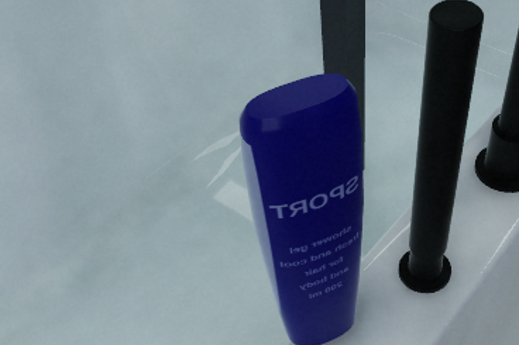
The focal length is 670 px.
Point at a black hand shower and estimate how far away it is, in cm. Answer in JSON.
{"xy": [454, 72], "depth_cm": 29.7}
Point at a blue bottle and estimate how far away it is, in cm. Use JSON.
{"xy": [294, 203], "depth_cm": 30.1}
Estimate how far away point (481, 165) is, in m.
0.486
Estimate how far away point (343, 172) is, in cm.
30.1
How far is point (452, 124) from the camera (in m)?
0.321
